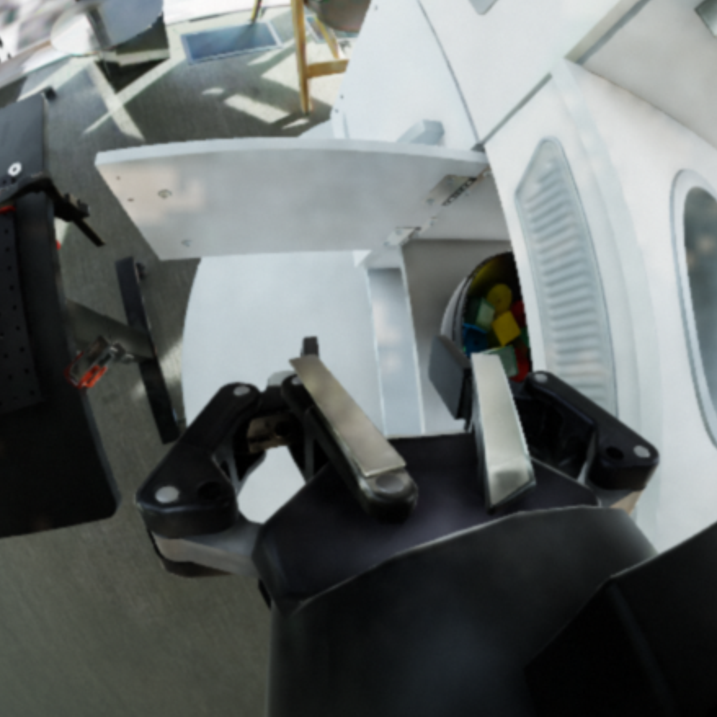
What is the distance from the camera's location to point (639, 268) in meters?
0.127

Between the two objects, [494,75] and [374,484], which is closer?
[374,484]

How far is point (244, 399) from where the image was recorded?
112mm

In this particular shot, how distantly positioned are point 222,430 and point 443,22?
0.994 feet

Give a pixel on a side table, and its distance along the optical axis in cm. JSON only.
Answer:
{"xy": [121, 35], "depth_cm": 77.8}

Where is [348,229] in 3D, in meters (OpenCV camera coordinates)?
(-0.007, -0.110, 0.318)

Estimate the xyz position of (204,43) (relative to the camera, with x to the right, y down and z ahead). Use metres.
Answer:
(-0.634, -1.416, 1.217)

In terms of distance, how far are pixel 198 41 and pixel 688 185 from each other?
1.911 meters

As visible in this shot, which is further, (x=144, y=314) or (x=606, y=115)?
(x=144, y=314)

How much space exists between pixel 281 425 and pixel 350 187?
0.182m

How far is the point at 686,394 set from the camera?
131 mm

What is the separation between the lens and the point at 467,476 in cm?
8.8

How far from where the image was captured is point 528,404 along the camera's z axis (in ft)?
0.416

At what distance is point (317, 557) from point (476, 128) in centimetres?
25.2

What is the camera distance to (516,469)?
7.5 centimetres

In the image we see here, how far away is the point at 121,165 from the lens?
162mm

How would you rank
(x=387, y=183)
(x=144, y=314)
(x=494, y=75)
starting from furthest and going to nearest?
(x=144, y=314) → (x=387, y=183) → (x=494, y=75)

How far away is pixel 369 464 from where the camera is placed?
0.252ft
